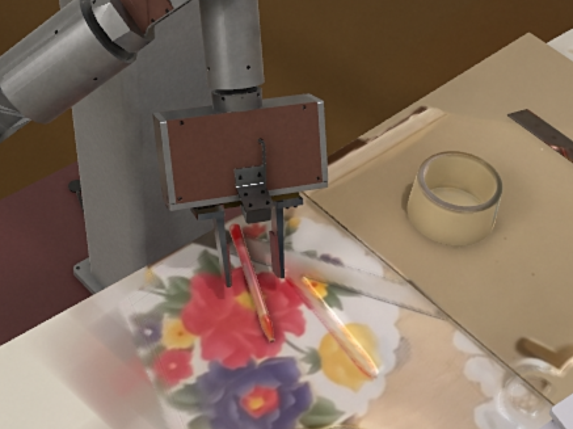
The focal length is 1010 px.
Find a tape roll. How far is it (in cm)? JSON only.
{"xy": [468, 210], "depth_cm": 102.3}
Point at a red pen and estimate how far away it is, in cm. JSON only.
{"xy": [239, 242], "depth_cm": 102.7}
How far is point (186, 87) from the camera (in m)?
1.24
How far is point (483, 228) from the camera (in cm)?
105.1
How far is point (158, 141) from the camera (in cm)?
92.2
